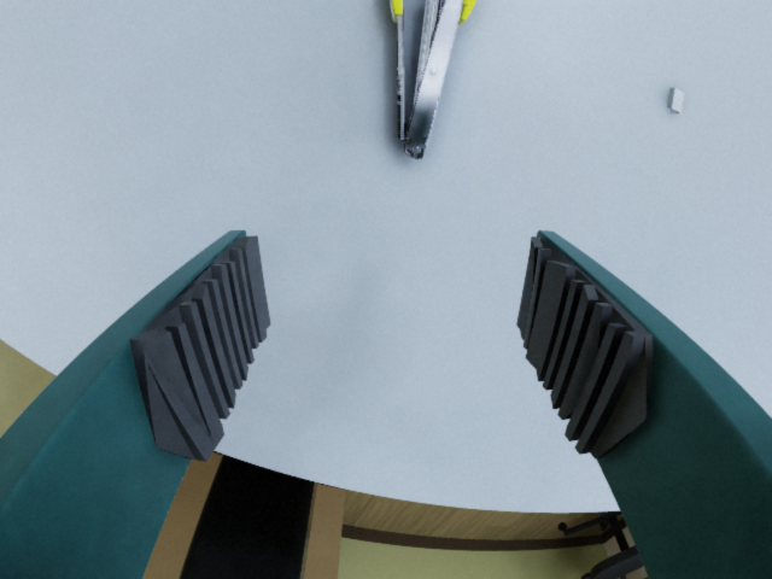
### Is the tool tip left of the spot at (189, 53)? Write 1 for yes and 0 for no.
0

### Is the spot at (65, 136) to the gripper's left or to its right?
left

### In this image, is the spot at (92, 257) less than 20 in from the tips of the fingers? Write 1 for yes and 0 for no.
1

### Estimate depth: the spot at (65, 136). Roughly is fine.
about 6 in

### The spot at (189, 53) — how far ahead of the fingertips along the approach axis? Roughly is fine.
about 4 in

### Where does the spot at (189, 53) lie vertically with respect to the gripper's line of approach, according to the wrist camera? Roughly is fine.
up 3 in

